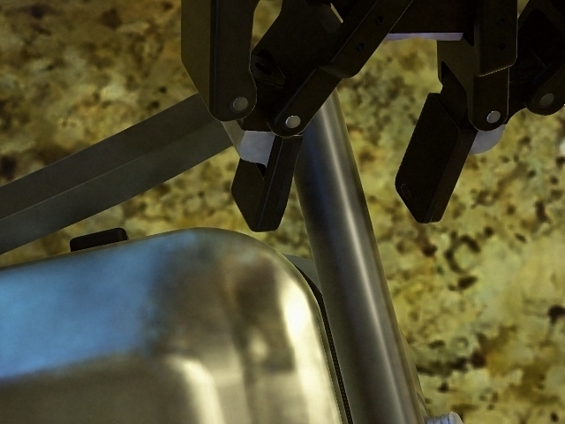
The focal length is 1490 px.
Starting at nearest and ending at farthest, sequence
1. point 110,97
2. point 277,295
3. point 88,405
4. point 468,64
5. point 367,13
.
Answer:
point 367,13 → point 468,64 → point 88,405 → point 277,295 → point 110,97

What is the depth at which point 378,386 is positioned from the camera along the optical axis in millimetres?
424

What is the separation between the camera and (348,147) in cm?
45.8

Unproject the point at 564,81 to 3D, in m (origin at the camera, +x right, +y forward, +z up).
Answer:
(0.084, 0.446, 0.039)

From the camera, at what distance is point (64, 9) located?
70.4 centimetres

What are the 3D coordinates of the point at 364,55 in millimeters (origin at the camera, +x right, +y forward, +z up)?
(22, 403, 42)

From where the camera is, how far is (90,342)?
0.486 m

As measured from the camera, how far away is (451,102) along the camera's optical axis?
45.4 cm

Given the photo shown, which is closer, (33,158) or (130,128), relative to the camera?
(130,128)

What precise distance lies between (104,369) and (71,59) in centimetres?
25.0

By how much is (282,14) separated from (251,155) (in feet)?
0.133

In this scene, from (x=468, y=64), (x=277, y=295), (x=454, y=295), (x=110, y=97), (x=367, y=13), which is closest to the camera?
(x=367, y=13)

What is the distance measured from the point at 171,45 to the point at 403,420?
0.318 m

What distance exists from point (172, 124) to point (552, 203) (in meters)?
0.234

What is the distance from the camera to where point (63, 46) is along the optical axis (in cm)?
69.7

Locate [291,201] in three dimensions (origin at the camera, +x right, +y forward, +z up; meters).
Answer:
(0.004, 0.663, 0.005)

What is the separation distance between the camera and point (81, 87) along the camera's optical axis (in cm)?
68.8

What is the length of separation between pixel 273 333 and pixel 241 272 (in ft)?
0.082

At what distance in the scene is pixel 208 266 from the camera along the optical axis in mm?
511

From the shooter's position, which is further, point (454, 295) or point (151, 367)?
point (454, 295)

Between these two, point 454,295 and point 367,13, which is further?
point 454,295

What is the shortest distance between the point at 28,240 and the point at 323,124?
0.132m

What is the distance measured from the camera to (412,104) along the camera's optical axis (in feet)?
2.228
